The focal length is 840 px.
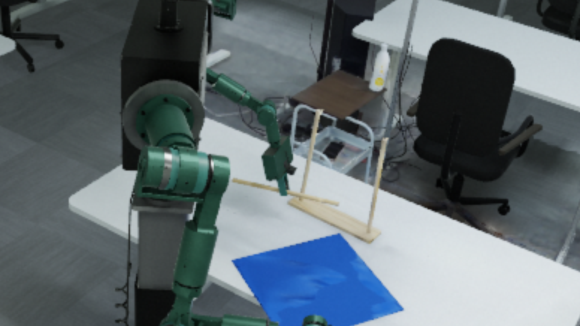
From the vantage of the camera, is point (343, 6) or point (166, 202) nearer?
point (166, 202)

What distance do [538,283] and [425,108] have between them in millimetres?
1205

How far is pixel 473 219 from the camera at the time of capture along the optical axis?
161.61 inches

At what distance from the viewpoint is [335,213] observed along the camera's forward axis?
292.7cm

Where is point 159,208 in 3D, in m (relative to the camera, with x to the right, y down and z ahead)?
(-0.317, 0.110, 2.051)

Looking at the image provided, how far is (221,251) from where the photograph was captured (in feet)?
8.914

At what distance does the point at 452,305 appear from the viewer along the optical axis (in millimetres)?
2602

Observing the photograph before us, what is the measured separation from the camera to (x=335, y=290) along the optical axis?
260.6cm

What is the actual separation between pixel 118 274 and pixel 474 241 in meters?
1.608

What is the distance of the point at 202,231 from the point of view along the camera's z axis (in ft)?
5.264

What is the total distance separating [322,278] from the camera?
2.647 meters

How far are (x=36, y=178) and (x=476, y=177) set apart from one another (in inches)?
84.45

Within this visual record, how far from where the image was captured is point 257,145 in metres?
3.272

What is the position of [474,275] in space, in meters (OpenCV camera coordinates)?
(0.598, 0.366, 2.733)

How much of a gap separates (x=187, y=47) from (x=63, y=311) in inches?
79.09

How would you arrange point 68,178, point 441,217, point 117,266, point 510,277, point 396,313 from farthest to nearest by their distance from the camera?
point 68,178 > point 117,266 > point 441,217 > point 510,277 > point 396,313
